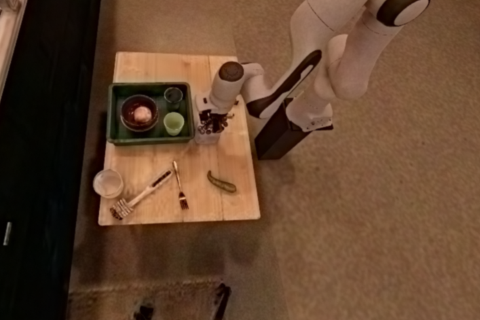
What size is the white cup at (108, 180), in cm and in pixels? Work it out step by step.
Physical size: about 10.2 cm
Endpoints: (108, 169), (108, 198)
Size in pixels = 198 - 169 = 29 px
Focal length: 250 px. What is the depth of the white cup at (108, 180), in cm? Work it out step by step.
Distance from the camera = focal length * physical size / size in pixels = 250 * 10.2 / 29 = 87.9 cm
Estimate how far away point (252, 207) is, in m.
0.990
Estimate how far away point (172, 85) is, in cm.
109.8
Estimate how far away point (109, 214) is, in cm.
91.0
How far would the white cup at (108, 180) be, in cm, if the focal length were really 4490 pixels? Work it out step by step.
Distance from the camera = focal length * physical size / size in pixels = 4490 * 10.2 / 29 = 1579.2 cm
